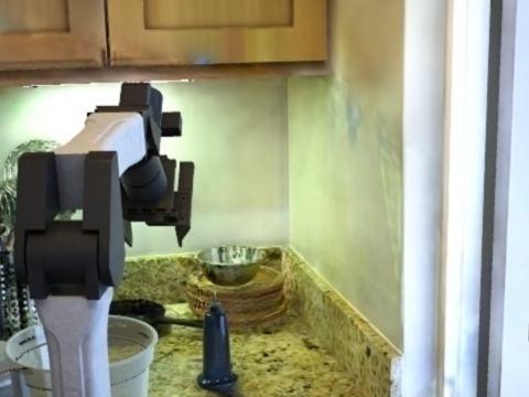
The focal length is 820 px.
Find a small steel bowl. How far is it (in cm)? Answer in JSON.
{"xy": [239, 268], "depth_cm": 153.5}
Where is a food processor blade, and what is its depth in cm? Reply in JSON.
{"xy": [216, 382], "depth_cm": 129.7}
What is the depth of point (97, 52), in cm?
129.9
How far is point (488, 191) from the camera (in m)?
1.817
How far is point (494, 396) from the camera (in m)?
1.161
